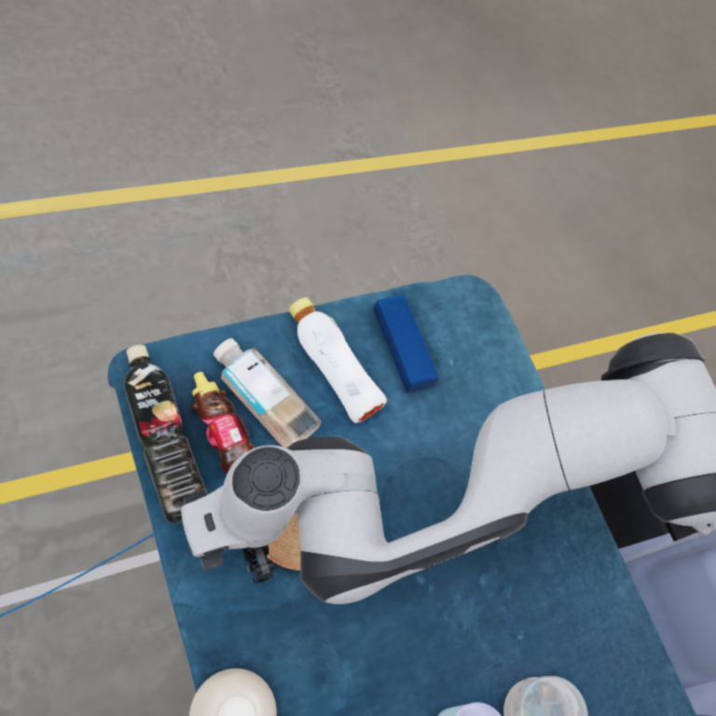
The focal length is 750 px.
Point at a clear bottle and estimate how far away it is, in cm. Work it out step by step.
Pixel: (267, 392)
Endpoints: (249, 410), (283, 379)
Size in the image = sqrt((283 - 249)^2 + (410 - 379)^2) = 46 px
Real size: about 7.1 cm
Depth = focal length * real size / size in the image = 750 * 7.1 / 46 = 115.8 cm
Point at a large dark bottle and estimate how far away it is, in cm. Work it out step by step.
Pixel: (157, 419)
Endpoints: (143, 445), (181, 433)
Size in the image = sqrt((181 - 143)^2 + (445 - 433)^2) = 40 px
Real size: about 5.6 cm
Depth = focal length * real size / size in the image = 750 * 5.6 / 40 = 105.0 cm
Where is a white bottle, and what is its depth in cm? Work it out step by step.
Pixel: (337, 363)
Endpoints: (301, 309), (372, 414)
Size in the image = sqrt((372 - 301)^2 + (414 - 309)^2) = 127 px
Real size: about 20.7 cm
Depth = focal length * real size / size in the image = 750 * 20.7 / 127 = 122.2 cm
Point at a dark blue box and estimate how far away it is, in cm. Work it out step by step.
Pixel: (394, 328)
Endpoints: (387, 297), (423, 387)
Size in the image = sqrt((423 - 387)^2 + (387 - 297)^2) = 97 px
Real size: about 17.0 cm
Depth = focal length * real size / size in the image = 750 * 17.0 / 97 = 131.4 cm
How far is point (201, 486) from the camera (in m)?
1.072
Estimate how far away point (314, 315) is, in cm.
122.1
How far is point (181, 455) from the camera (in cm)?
107.9
